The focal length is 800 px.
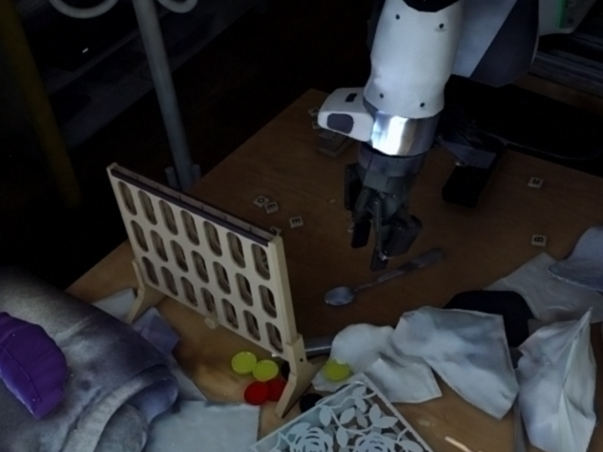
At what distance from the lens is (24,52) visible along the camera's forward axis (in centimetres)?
204.1

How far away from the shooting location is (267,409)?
957mm

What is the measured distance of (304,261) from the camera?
44.85 inches

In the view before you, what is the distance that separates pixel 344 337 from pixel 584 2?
0.865 m

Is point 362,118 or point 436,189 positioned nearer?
point 362,118

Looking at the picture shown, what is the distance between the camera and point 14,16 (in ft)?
6.507

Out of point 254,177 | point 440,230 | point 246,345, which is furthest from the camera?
point 254,177

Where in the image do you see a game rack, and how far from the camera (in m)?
(222, 312), 0.975 m

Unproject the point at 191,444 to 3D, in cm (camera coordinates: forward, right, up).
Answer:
(92.1, -12.8, -25.4)

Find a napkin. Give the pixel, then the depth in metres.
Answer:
(436, 337), 0.969 metres

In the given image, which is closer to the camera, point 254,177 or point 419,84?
point 419,84

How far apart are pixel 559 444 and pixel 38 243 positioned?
71.06 inches

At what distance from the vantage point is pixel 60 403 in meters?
0.877

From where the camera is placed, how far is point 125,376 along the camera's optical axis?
90.7cm

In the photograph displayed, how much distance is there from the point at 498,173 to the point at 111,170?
61.4cm

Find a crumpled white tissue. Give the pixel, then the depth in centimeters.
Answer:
(369, 343), 97.6 centimeters

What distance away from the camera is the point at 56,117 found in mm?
2575

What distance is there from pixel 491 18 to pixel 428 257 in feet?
1.223

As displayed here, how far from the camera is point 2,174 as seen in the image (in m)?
2.657

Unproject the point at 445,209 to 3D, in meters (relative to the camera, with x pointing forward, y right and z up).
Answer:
(1.193, 0.213, 0.025)
